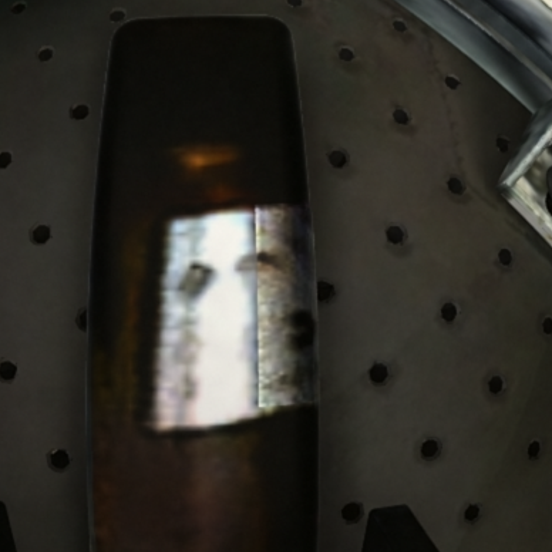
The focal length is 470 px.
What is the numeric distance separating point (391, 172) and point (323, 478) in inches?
3.18

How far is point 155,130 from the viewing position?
0.09m

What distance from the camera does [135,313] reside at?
0.261ft

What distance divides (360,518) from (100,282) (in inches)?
3.33

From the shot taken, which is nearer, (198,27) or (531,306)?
(198,27)

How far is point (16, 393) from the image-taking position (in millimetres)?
98

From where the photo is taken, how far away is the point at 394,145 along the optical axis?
0.12 meters

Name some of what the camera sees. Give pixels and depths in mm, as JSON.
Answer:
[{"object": "long black box", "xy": [168, 478], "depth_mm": 75}]

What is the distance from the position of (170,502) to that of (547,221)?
4.66 inches

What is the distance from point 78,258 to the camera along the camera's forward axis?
10.6 centimetres

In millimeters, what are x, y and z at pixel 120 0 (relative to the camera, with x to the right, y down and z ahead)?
(-47, -85, 120)

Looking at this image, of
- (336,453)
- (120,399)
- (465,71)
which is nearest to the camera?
(120,399)

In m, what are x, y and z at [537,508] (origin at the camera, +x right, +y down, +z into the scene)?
(0.078, 0.070, 0.113)

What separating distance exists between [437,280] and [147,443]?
0.08m

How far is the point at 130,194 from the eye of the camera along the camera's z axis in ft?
0.27

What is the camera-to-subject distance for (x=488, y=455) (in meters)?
0.11

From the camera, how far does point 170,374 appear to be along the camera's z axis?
79 millimetres
